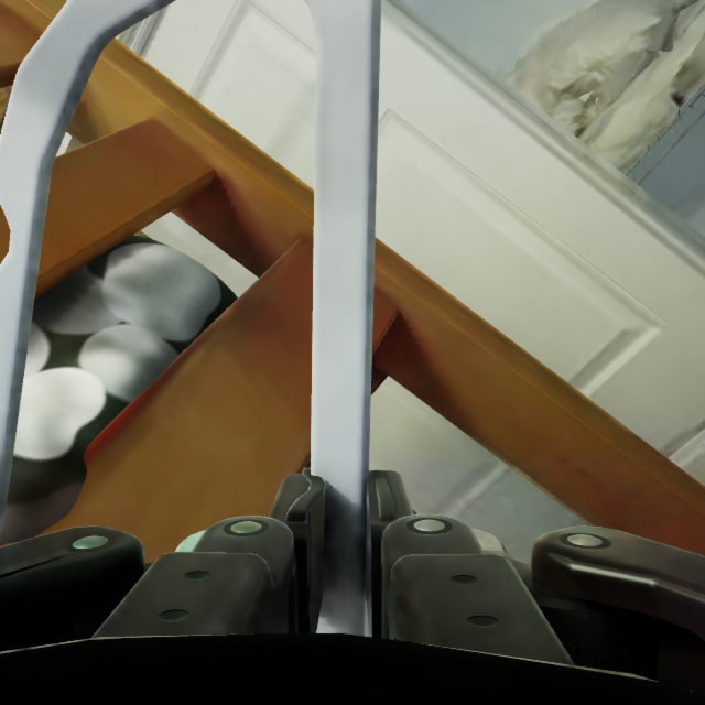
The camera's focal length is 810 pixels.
Between the point at (x=659, y=495) and the point at (x=701, y=674), the one more in the foreground is the point at (x=701, y=674).
The estimated depth of the point at (x=261, y=313) from the camera is 52.9cm.
The camera's distance to the point at (x=507, y=436) comes out to 65.5cm.
